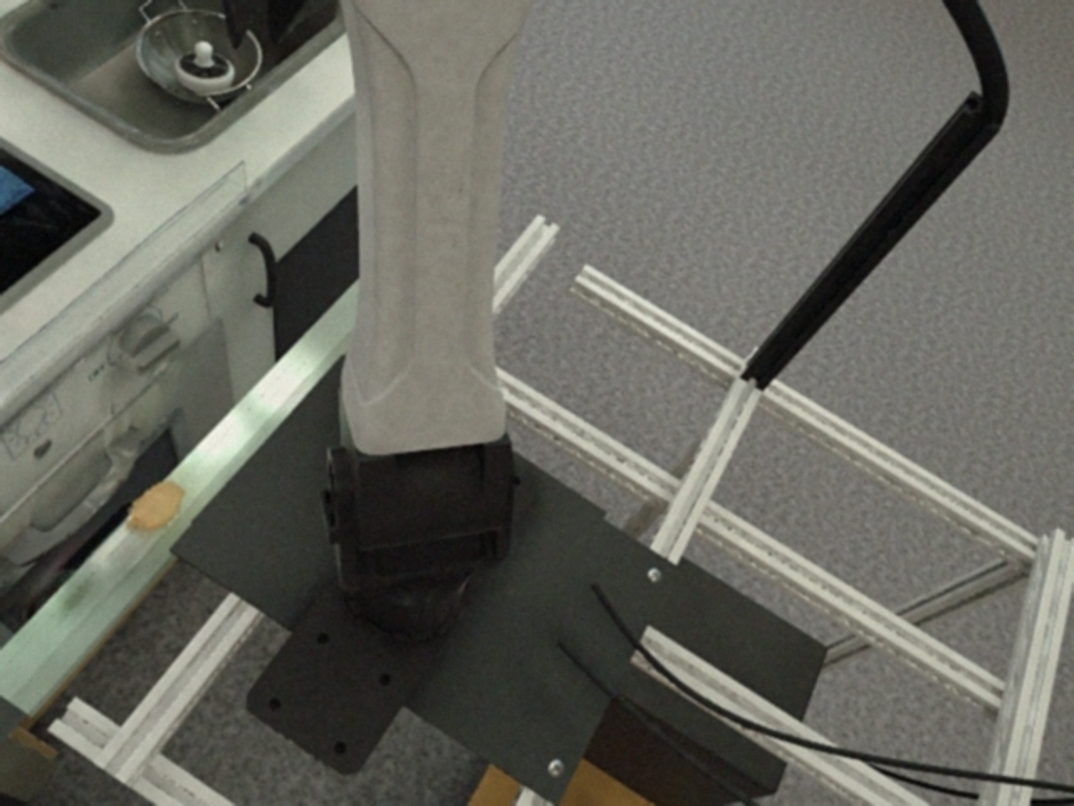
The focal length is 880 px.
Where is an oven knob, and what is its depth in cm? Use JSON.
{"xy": [138, 336], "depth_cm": 60.1}
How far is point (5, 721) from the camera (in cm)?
77.6
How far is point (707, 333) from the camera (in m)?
1.498
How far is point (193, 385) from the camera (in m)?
0.738
